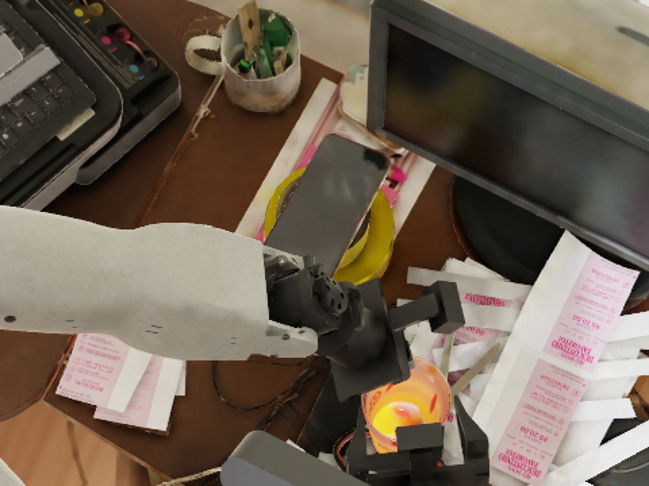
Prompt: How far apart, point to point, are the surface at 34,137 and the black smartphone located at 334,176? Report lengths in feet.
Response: 1.0

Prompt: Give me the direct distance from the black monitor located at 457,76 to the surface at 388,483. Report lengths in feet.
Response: 1.3

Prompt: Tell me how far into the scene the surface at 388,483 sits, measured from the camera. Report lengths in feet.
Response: 9.4

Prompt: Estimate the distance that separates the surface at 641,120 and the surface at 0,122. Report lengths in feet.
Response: 2.2

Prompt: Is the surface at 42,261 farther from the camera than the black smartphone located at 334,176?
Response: no

